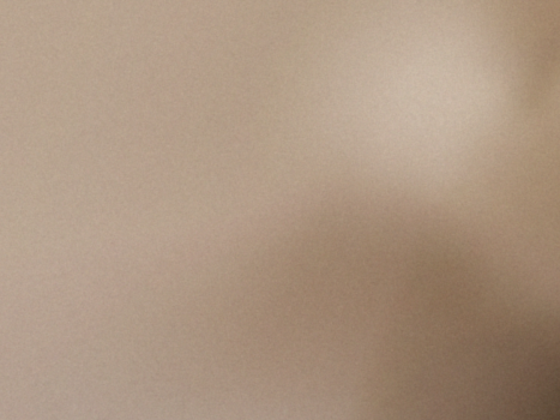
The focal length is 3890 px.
Prompt: Point <271, 213> closer than 0.85m to the lens? (yes/no)
Response: No.

Prompt: Point <308, 4> closer than 0.7m to the lens? (yes/no)
Response: No.

Prompt: Point <86, 89> closer than 3m to the lens? (yes/no)
Response: Yes.

